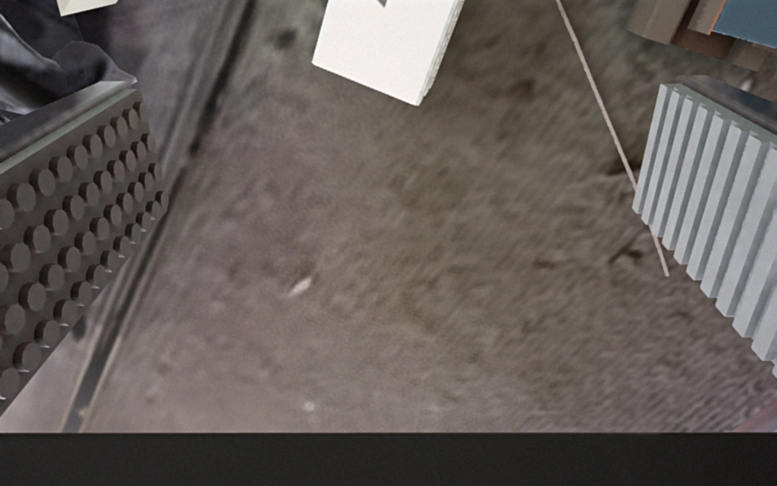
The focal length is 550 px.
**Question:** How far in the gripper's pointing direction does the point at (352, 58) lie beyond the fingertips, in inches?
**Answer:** Around 2.3 inches to go.

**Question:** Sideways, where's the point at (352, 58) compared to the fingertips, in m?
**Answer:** Should be 0.013 metres to the left.

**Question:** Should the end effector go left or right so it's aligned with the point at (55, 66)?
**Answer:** It's left for the point at (55, 66).

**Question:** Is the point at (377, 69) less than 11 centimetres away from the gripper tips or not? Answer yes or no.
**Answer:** Yes

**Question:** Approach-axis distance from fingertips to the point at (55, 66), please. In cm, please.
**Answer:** The point at (55, 66) is 7.6 centimetres ahead.

